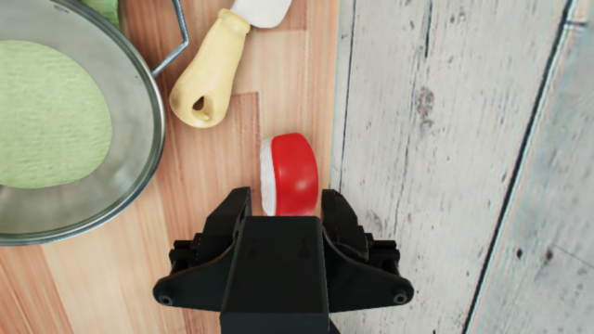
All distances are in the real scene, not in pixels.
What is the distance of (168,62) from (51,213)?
0.081m

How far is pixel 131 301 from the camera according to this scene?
0.709 ft

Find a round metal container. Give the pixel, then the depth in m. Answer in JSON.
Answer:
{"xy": [91, 30], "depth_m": 0.134}

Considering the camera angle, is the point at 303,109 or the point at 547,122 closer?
the point at 547,122

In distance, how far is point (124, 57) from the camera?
137 millimetres

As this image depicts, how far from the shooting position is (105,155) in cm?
16.4

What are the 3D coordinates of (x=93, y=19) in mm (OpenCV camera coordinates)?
(-69, -50, 122)

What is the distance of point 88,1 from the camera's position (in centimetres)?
14.3

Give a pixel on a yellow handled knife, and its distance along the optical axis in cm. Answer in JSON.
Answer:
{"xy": [208, 60], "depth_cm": 16.5}

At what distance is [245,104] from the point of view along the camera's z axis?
0.648 ft

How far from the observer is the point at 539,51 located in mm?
111

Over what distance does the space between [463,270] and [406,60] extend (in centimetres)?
9.5

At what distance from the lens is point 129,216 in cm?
19.4

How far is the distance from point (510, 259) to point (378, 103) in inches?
3.64

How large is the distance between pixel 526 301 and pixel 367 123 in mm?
108

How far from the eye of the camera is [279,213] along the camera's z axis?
204mm

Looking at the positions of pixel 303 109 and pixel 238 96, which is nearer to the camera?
pixel 238 96

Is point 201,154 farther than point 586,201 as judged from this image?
Yes

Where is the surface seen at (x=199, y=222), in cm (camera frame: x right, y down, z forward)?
(-5.8, 3.3, 21.5)
